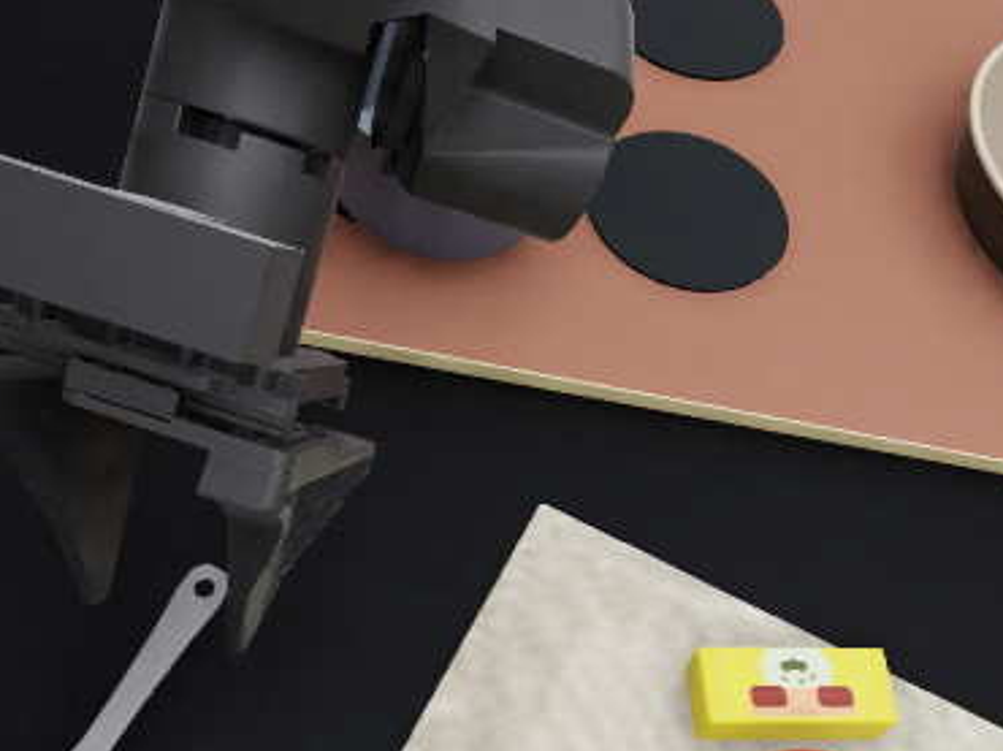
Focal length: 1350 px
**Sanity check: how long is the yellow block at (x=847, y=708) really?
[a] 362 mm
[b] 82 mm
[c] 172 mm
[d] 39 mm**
[b]

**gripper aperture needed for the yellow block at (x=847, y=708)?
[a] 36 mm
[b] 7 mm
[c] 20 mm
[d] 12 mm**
[a]

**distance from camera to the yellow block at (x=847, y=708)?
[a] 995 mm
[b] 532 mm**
[b]

